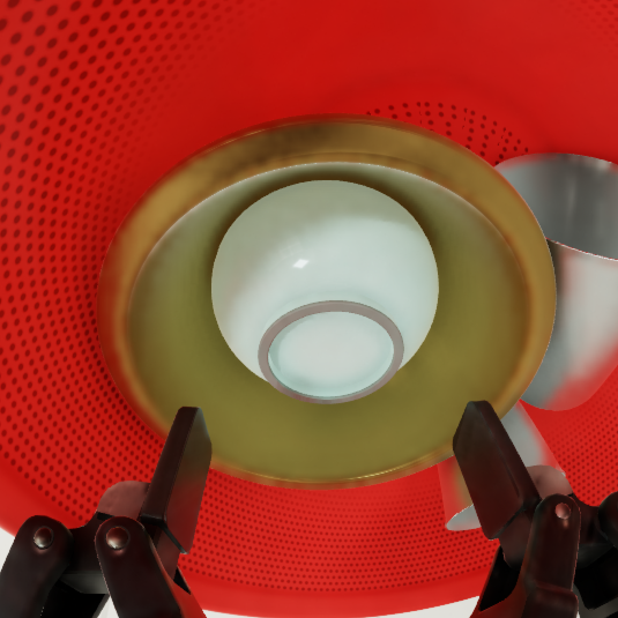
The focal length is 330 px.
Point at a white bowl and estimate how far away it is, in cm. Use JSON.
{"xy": [358, 310], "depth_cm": 12.4}
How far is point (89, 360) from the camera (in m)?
0.12
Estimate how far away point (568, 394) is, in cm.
14.0
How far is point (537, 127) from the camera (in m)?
0.14
